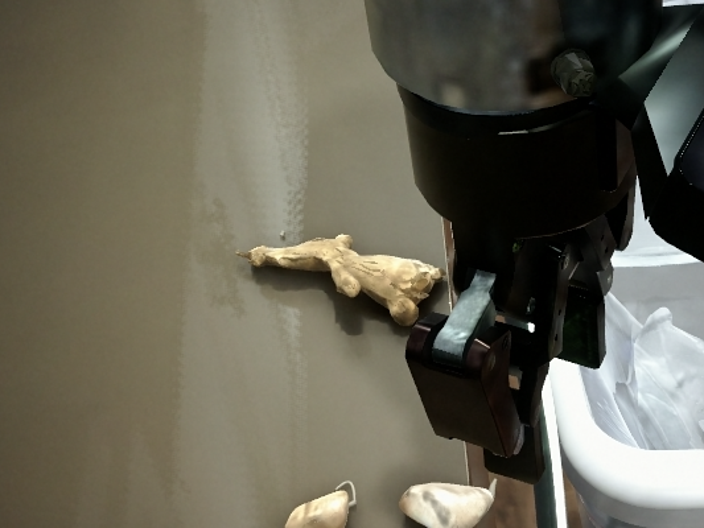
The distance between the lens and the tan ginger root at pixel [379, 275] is 70.8 cm.
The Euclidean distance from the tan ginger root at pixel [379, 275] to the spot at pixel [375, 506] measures 12.5 cm.
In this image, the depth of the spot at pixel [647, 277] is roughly 138.2 cm.
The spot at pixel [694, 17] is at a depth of 41.3 cm.
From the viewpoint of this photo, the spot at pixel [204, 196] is 80.4 cm away.
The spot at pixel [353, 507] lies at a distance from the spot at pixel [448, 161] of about 25.2 cm.
